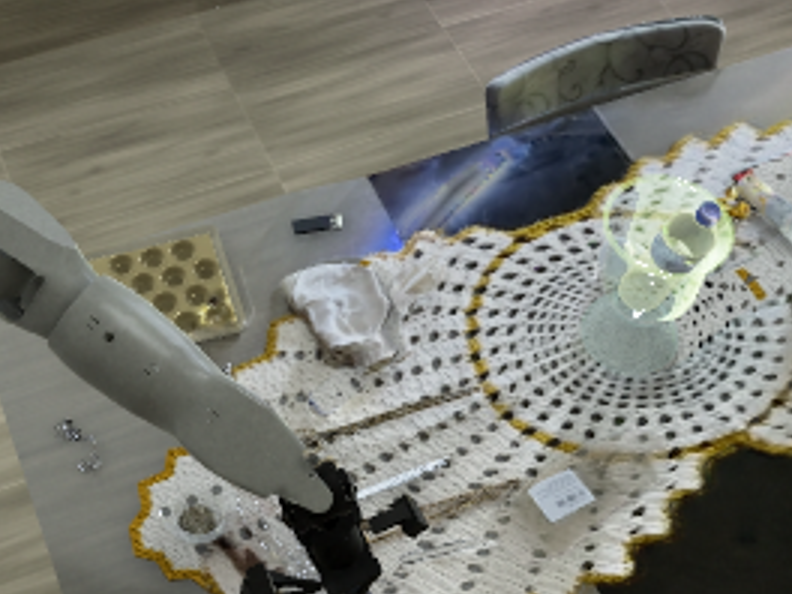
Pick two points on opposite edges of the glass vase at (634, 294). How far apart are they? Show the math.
True size ~ 28.5 cm
Edge pixels: (600, 363), (690, 183)
Apparent size = sqrt((690 - 600)**2 + (363 - 183)**2) = 201 px
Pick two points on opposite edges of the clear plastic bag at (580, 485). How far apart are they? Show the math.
True size ~ 10.1 cm
Edge pixels: (561, 459), (605, 518)
Apparent size = sqrt((605 - 561)**2 + (518 - 459)**2) = 74 px
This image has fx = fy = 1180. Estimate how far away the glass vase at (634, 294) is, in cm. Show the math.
Distance = focal length * true size / apparent size = 1180 * 28.5 / 201 = 167.3 cm
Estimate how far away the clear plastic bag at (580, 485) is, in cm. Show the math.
Distance = focal length * true size / apparent size = 1180 * 10.1 / 74 = 161.1 cm
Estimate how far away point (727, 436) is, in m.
1.65
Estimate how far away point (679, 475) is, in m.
1.62
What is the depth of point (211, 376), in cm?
121.0
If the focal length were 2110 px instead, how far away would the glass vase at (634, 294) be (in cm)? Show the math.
Distance = focal length * true size / apparent size = 2110 * 28.5 / 201 = 299.2 cm
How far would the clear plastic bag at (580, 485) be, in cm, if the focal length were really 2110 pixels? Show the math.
Distance = focal length * true size / apparent size = 2110 * 10.1 / 74 = 288.0 cm
